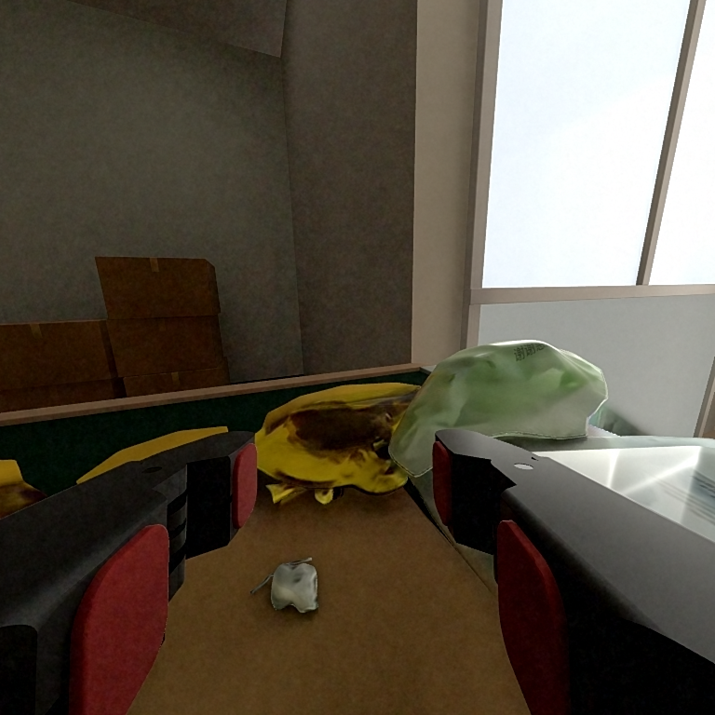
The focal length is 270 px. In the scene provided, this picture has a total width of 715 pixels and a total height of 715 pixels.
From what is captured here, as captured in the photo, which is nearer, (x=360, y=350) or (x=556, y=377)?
(x=556, y=377)

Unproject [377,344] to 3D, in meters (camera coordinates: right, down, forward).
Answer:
(0.078, -0.052, 1.040)

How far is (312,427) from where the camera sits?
0.273m

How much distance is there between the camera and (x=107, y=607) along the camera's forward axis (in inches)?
2.05

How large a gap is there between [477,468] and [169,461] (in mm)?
123

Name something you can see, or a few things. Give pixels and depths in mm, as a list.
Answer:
- green white plastic bag [557,405]: 302 mm

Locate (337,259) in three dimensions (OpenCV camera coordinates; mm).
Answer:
(-105, -515, 1406)

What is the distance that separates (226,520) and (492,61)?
43.03 inches

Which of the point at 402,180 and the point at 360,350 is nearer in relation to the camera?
the point at 402,180

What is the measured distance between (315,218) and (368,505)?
6.161 ft

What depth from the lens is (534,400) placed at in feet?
0.992

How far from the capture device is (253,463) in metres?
0.140

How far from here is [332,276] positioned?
1.520m

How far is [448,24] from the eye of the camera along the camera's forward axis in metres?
0.665

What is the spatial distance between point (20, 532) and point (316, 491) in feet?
0.604

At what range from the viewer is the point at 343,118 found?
113.6 centimetres

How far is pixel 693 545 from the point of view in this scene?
0.176 ft

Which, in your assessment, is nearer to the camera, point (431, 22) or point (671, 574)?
point (671, 574)
